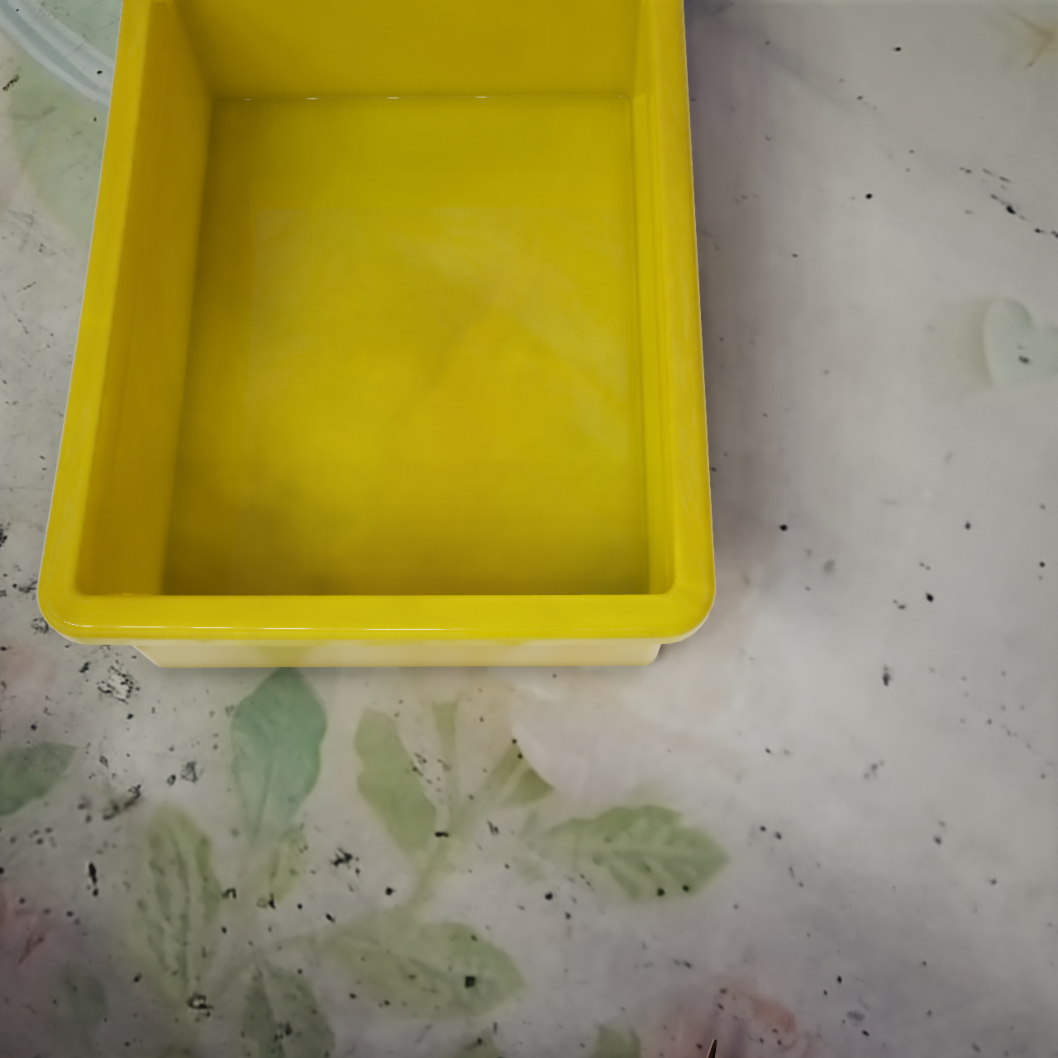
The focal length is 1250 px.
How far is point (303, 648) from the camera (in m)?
0.37
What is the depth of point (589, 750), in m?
0.39
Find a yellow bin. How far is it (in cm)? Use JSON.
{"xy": [426, 426], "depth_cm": 42.5}
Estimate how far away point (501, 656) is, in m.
0.38
